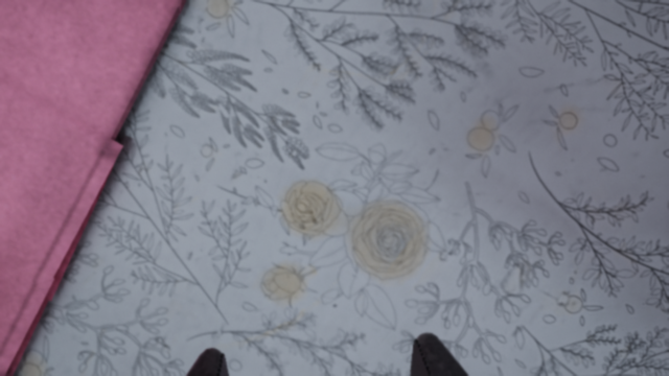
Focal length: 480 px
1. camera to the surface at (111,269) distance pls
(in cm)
23.6
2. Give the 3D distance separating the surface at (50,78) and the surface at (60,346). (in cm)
13.1
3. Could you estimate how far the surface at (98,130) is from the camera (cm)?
22.3
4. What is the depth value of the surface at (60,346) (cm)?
23.9
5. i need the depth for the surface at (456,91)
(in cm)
22.8
